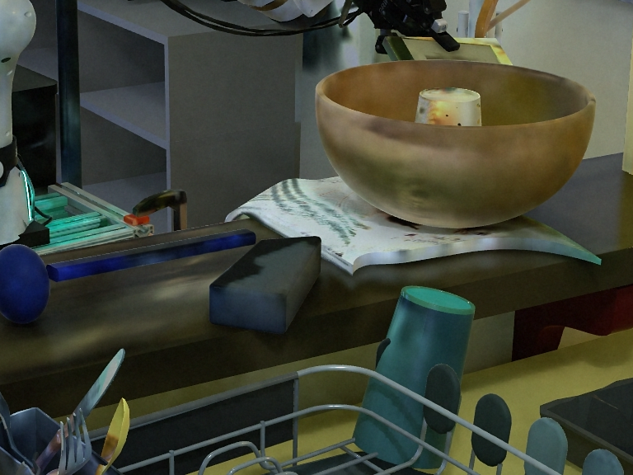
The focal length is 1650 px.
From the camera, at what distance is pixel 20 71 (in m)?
2.860

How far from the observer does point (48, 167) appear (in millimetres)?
2822

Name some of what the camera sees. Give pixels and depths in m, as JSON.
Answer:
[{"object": "dark rectangular block", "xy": [255, 302], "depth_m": 1.381}, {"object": "wooden bowl", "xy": [421, 160], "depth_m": 1.515}]

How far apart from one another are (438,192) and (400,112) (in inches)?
9.30

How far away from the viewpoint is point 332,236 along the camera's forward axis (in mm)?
1590

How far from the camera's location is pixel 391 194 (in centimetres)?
155.6

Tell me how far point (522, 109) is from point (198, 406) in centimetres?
58.0

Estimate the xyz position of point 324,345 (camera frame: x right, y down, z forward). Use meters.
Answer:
(0.007, 0.095, 1.443)

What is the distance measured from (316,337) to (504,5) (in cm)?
248.4

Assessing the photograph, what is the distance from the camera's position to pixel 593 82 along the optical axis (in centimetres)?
359.4

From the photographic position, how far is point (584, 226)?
1.671 m

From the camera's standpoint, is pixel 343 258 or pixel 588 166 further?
pixel 588 166

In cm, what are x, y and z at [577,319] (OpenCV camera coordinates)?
(26.8, 8.4, 169.5)

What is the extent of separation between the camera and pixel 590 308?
167.4cm

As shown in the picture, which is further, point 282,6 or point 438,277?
point 282,6

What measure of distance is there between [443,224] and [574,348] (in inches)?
11.01

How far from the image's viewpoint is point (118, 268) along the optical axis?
140.7cm

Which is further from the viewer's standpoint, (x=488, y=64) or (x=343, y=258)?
(x=488, y=64)
